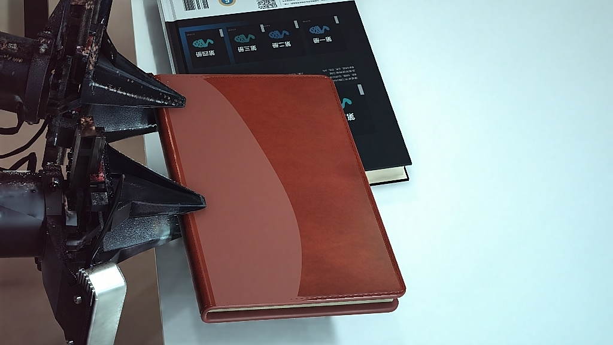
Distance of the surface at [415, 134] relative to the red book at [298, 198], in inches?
Roughly 8.0 inches
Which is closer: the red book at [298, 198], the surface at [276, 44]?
The red book at [298, 198]
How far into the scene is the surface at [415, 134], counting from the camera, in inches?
Roughly 42.2 inches
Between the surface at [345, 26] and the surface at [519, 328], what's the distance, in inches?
Roughly 12.8 inches
